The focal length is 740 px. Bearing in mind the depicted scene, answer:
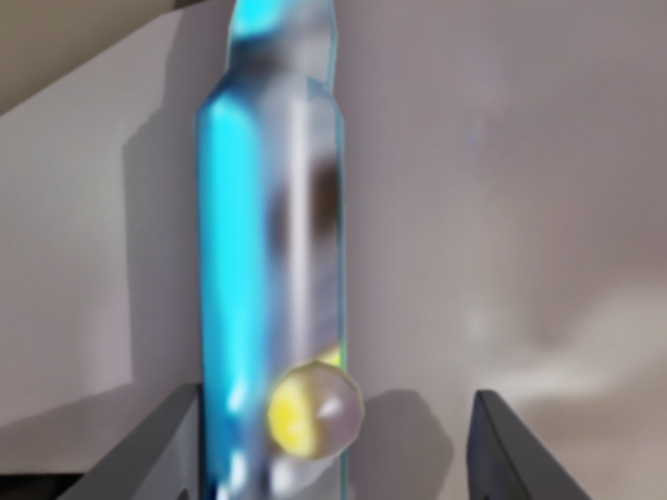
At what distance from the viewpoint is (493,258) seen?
11.9 centimetres

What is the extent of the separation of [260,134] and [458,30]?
0.042 m

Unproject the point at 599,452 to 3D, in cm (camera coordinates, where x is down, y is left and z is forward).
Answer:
(3.3, -4.3, 11.8)

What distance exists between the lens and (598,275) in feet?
0.388

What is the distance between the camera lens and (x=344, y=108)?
0.395 feet

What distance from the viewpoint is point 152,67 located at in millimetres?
121

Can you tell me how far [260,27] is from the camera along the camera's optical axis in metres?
0.103

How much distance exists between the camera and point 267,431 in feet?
0.323

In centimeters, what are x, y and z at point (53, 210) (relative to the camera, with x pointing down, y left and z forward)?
(-0.6, 4.5, 12.1)

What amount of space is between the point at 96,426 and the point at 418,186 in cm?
6.5

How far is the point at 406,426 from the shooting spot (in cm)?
11.9

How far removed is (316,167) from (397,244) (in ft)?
0.080

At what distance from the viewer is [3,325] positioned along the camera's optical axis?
0.396ft

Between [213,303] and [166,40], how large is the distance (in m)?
0.047

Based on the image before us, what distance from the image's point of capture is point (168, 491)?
89 millimetres

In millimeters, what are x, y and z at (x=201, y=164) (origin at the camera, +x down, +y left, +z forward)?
(-12, 18, 103)

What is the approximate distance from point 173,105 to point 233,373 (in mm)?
47
